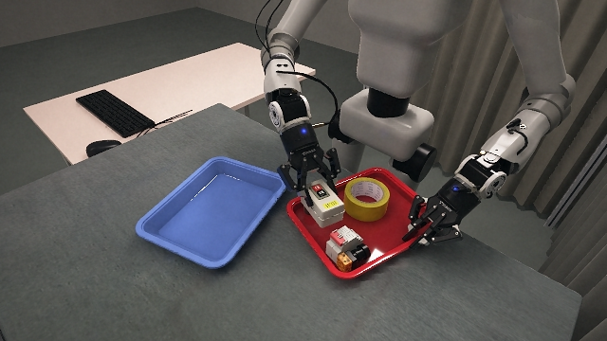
Which has the larger distance to the camera, the black keyboard @ (101, 101) or the blue tray @ (185, 220)? Answer: black keyboard
Tell me if the yellow tape @ (377, 213) is wider than 9 inches. (Y/N) Answer: N
Which is the more distant of the off-white switch box @ (326, 210) and the yellow tape @ (377, 213)? Answer: yellow tape
